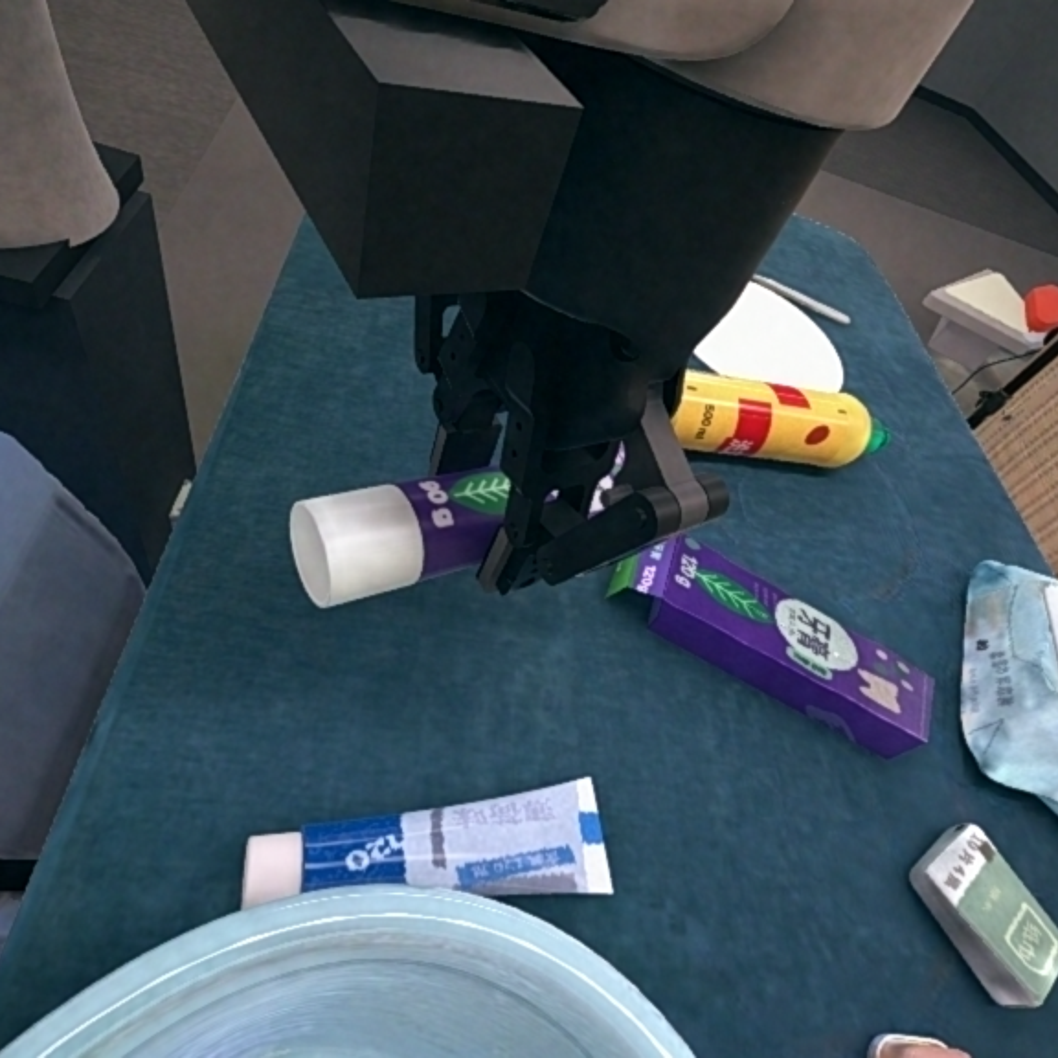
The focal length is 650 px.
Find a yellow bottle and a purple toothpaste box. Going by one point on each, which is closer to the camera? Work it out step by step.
Yellow bottle: pixel (730, 401), depth ≈ 49.0 cm
Purple toothpaste box: pixel (706, 621), depth ≈ 38.7 cm
Comparison: 38.7 < 49.0
Answer: purple toothpaste box
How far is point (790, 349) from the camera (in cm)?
67.4
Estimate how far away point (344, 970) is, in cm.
21.6
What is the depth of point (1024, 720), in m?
0.413
